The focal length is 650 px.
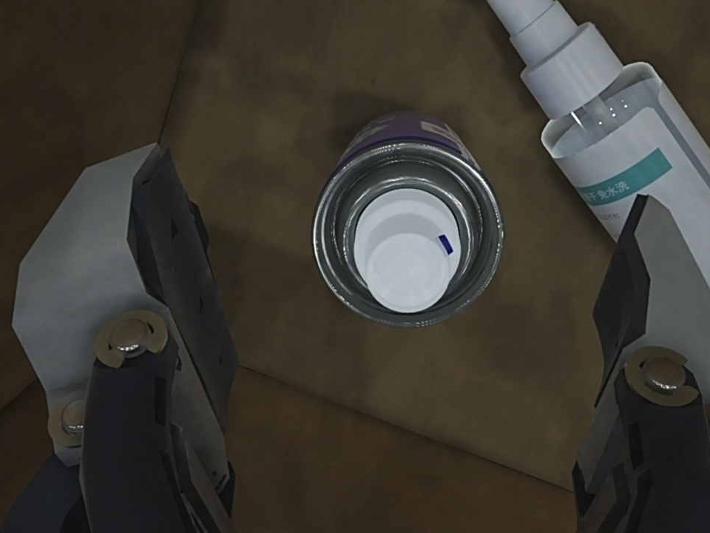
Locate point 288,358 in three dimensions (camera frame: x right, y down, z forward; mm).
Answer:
(-27, 38, 265)

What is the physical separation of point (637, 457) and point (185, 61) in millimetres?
205

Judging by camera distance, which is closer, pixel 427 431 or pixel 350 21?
pixel 350 21

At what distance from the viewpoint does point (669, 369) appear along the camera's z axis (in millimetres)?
82

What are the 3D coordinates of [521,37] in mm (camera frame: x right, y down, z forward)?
(51, -70, 197)

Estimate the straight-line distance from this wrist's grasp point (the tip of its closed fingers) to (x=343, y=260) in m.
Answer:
0.025

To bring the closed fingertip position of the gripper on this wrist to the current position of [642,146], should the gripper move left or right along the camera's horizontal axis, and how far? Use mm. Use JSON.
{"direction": "right", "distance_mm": 75}

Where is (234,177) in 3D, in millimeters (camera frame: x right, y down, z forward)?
(-45, -34, 243)

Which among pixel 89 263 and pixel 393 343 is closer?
pixel 89 263

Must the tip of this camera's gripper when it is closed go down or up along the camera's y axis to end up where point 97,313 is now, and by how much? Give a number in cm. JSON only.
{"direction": "down", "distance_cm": 2.0}

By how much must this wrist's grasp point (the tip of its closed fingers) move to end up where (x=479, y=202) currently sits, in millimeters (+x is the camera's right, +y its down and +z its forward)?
(20, -1, 23)

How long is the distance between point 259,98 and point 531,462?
0.603 feet

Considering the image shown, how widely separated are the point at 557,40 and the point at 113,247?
0.156 metres

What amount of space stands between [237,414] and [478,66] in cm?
15.1

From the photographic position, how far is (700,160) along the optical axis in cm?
19.5

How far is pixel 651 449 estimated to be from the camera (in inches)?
2.94

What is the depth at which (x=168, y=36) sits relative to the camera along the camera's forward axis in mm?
210

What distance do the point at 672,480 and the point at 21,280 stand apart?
0.082 metres

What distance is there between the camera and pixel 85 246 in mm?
87

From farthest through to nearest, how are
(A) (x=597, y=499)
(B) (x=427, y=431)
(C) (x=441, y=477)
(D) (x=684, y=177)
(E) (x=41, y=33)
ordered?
(B) (x=427, y=431), (C) (x=441, y=477), (D) (x=684, y=177), (E) (x=41, y=33), (A) (x=597, y=499)

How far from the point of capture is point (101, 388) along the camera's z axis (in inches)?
3.00

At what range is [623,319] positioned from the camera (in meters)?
0.105

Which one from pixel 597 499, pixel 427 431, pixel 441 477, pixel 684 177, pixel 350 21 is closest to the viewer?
pixel 597 499

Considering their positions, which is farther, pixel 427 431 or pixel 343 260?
pixel 427 431

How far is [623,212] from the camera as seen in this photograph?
20.3 cm

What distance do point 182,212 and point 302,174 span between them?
13.8 centimetres

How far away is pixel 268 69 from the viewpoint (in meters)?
0.230
